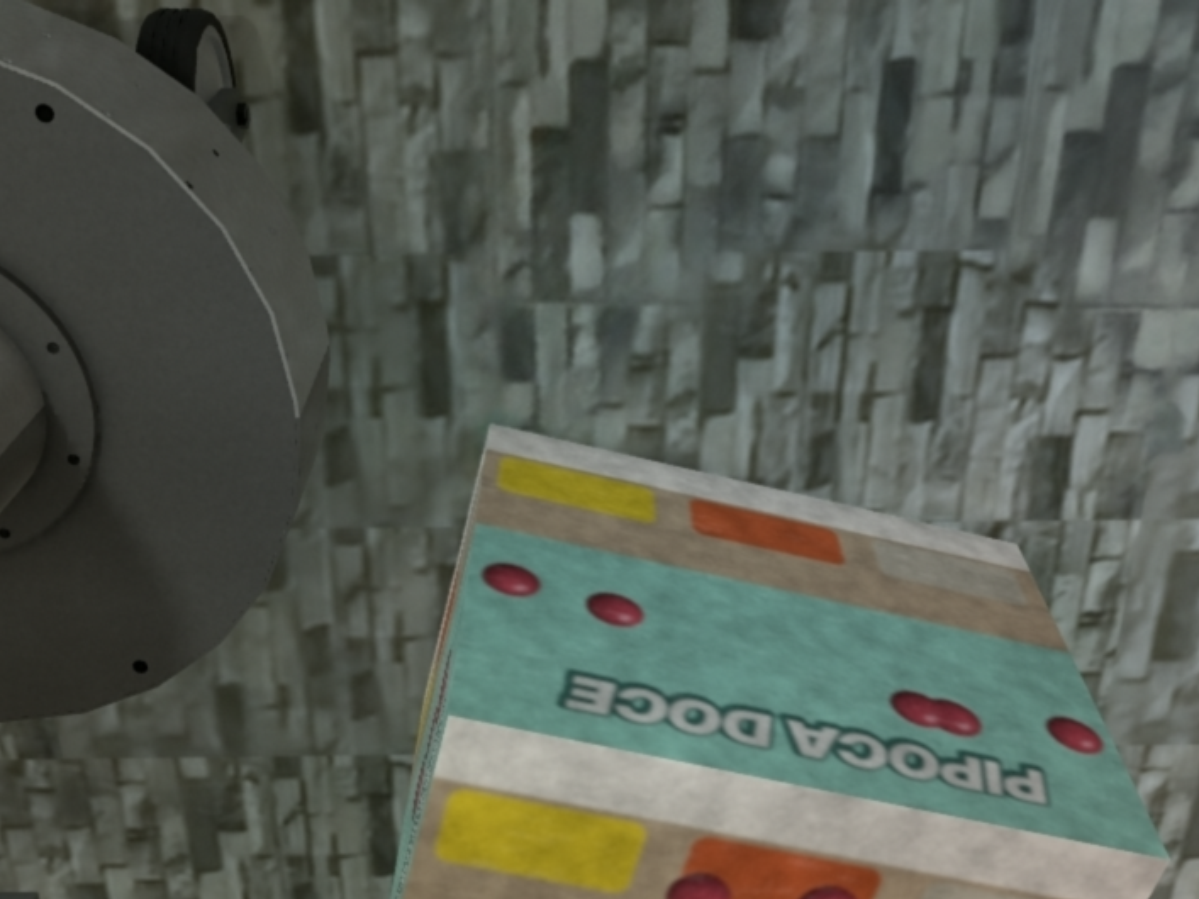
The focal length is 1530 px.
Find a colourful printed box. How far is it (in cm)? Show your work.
Pixel: (774, 796)
Opposite edges: (419, 731), (1169, 858)
Apparent size = √((1169 - 419)² + (858 - 731)²) = 761 px
Actual size ≈ 56.6 cm
Distance = focal length · actual size / apparent size = 1530 · 56.6 / 761 = 113.8 cm
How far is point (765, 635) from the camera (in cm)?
127.5
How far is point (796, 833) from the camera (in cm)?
112.6
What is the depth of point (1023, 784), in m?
1.18
